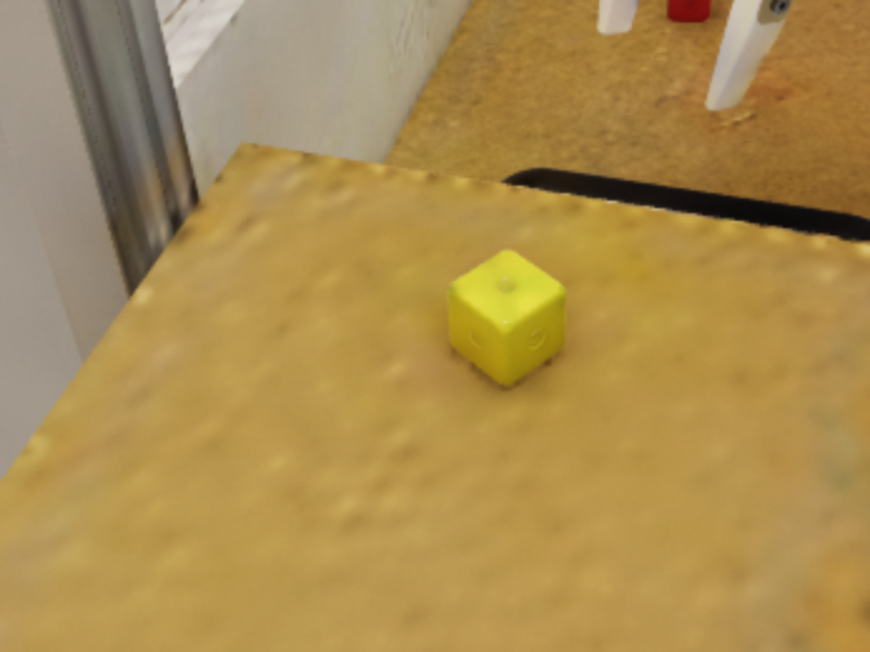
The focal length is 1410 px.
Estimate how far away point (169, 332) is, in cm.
61.1
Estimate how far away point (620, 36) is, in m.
1.117
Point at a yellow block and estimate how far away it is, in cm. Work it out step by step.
Pixel: (505, 329)
Opposite edges: (476, 268), (539, 363)
Size in the image = sqrt((539 - 476)^2 + (363 - 268)^2) = 114 px
Real size: about 4.6 cm
Distance from the camera = focal length * real size / size in the image = 1410 * 4.6 / 114 = 56.9 cm
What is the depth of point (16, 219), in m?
0.805
